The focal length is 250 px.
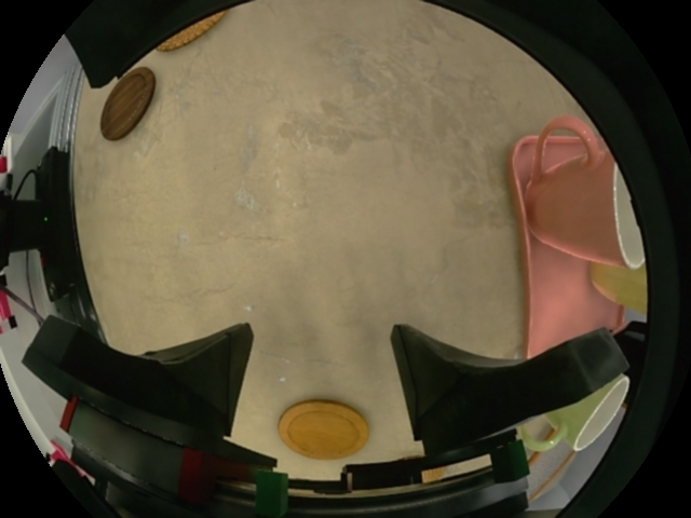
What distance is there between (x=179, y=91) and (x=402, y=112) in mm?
209

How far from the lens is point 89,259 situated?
0.596 feet

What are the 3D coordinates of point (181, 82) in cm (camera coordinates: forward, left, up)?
(16.1, 15.9, 17.1)

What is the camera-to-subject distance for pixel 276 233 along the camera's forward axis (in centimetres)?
18.3

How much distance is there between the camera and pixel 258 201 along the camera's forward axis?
17.9cm

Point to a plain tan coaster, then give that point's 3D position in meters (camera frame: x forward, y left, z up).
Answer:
(342, 430), at (0.202, 0.003, -0.166)

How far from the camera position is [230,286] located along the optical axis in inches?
7.39

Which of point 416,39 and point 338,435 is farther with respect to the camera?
point 338,435

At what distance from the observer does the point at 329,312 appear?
191 mm

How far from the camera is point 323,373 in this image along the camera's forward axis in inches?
7.83

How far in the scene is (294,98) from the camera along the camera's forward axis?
16.8 cm

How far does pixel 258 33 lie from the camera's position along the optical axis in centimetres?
15.6

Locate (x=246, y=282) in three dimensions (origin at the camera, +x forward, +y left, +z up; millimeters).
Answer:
(187, 79, -19)

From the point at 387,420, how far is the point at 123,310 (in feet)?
0.99

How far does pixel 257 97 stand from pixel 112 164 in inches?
7.05

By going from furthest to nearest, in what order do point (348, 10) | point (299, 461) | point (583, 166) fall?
1. point (299, 461)
2. point (348, 10)
3. point (583, 166)

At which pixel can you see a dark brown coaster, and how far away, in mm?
(114,117), 155 mm

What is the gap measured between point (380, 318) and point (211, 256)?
0.483ft

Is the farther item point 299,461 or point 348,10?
point 299,461
